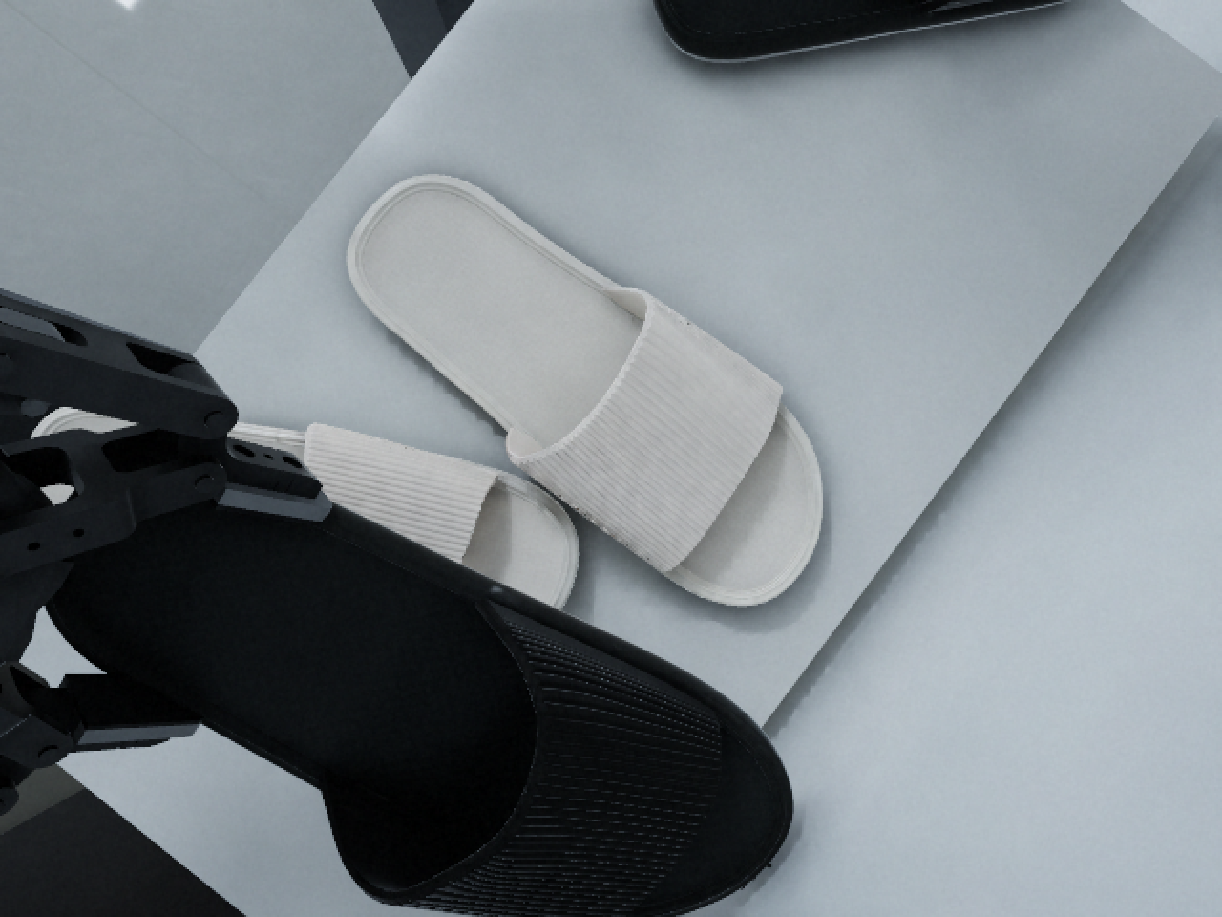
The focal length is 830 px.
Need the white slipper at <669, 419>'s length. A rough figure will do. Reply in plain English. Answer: Somewhere around 0.25m.
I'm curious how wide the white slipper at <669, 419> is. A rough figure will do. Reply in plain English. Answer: Somewhere near 0.09m.
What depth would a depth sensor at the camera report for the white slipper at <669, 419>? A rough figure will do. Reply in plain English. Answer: It's roughly 0.34m from the lens.
